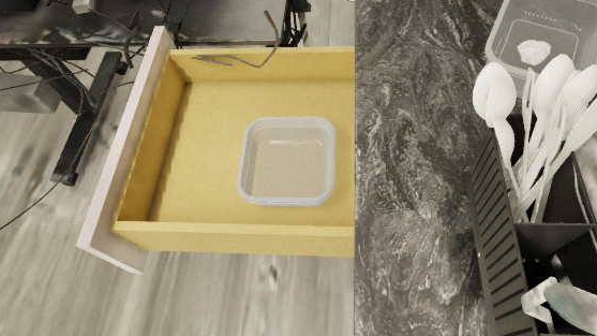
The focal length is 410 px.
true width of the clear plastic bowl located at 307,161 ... 0.149 m
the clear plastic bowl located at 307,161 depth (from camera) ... 0.692 m
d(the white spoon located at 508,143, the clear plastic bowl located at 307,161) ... 0.406 m
